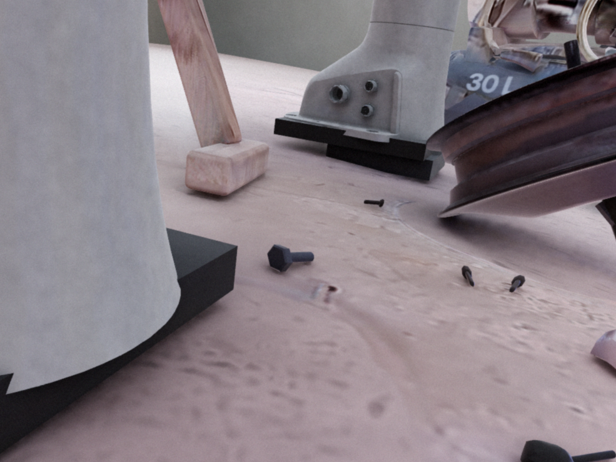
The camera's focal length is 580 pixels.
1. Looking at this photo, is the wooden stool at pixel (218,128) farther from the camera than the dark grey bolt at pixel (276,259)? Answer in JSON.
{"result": true}
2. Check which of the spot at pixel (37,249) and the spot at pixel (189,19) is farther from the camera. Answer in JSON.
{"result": "spot at pixel (189,19)"}
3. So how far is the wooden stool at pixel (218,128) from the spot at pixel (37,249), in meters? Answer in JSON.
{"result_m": 0.371}
